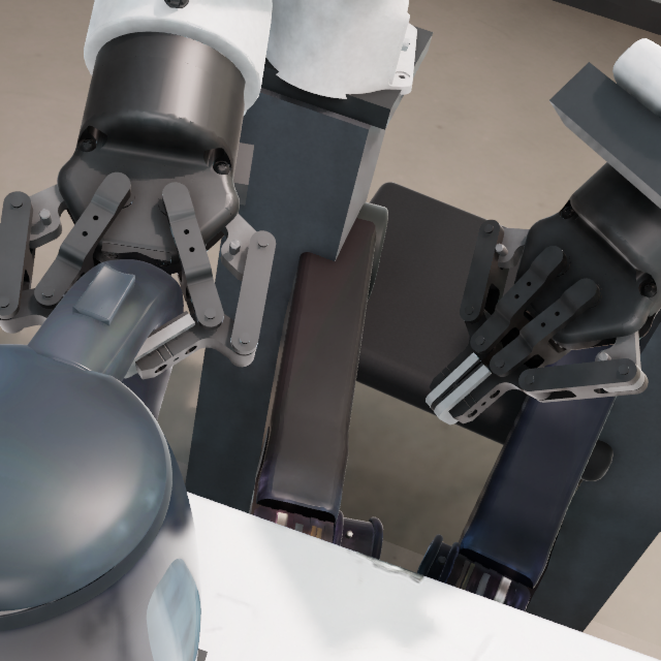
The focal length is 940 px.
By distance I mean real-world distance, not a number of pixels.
<question>Length of the straight line joining the spot at pixel (x=251, y=186) and the spot at pixel (x=83, y=352)? No need to be exact.</question>
<answer>approx. 29 inches</answer>
<question>Range to the spot at pixel (x=256, y=509)? No need to be exact.</question>
<answer>approx. 34 inches</answer>
<question>From this vantage point, how far off is the spot at pixel (x=527, y=270)? No need to be exact.</question>
<answer>approx. 20 inches</answer>
<question>What's the z-distance of the spot at pixel (x=251, y=186) from the camera? No need to be exact.</question>
<answer>approx. 42 inches</answer>
<question>Could you check which is nearer to the camera, the spot at pixel (x=350, y=313) or the spot at pixel (x=367, y=488)?</question>
<answer>the spot at pixel (x=350, y=313)</answer>
<question>How far is the spot at pixel (x=83, y=352) from me, looking through this camera? No need to be exact.</question>
<answer>approx. 14 inches</answer>
<question>What's the spatial distance between the spot at pixel (x=321, y=193) and the spot at pixel (x=350, y=313)? No need to be exact.</question>
<answer>approx. 5 inches</answer>
<question>How far away from the viewer does the spot at pixel (x=321, y=193) sit? No need to be exact.</question>
<answer>approx. 41 inches</answer>
